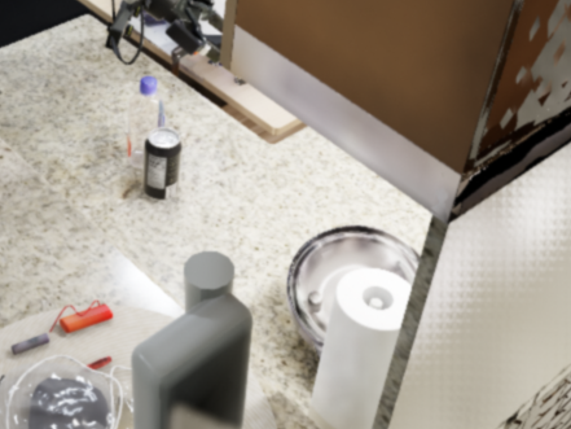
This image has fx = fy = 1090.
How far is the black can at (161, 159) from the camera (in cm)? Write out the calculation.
Physical span ≈ 13.1 cm
Edges: (159, 200), (164, 127)
Span in pixels = √((164 - 159)² + (200 - 127)²) = 73 px
Depth = focal length × physical span / span in pixels = 1090 × 13.1 / 73 = 195.6 cm
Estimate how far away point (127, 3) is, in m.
1.82
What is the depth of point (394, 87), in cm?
103.5
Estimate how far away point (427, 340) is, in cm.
118.2
